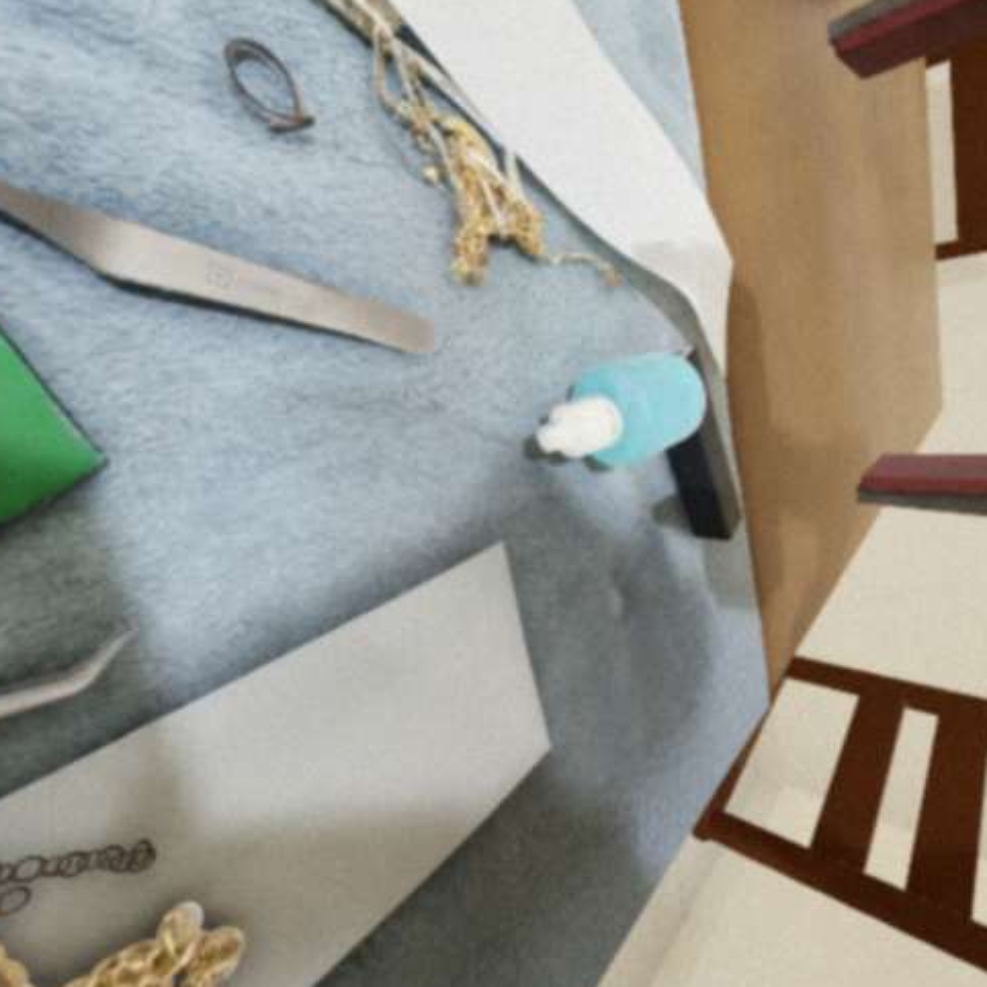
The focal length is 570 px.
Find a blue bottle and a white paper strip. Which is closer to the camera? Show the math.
Blue bottle: pixel (674, 385), depth ≈ 19.2 cm
White paper strip: pixel (629, 185), depth ≈ 22.1 cm
Compare the depths: 19.2 < 22.1
Closer to the camera: blue bottle
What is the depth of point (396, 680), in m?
0.147
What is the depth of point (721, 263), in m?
0.295
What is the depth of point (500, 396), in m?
0.181
